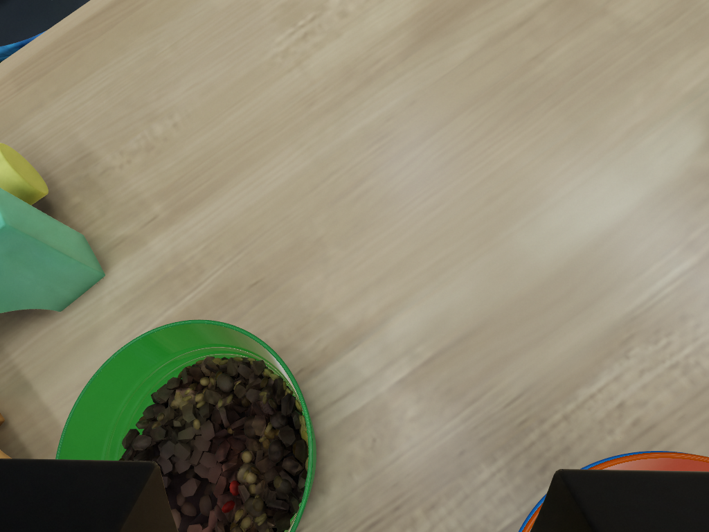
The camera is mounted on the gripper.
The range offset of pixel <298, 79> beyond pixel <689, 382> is 10.8 cm.
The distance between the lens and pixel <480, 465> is 23.9 cm.
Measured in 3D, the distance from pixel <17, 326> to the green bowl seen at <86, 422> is 11.8 cm.
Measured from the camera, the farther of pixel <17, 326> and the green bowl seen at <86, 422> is pixel <17, 326>.
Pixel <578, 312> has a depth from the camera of 25.2 cm.
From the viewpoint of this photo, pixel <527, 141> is 28.9 cm away.
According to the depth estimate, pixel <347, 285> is 28.3 cm from the camera.
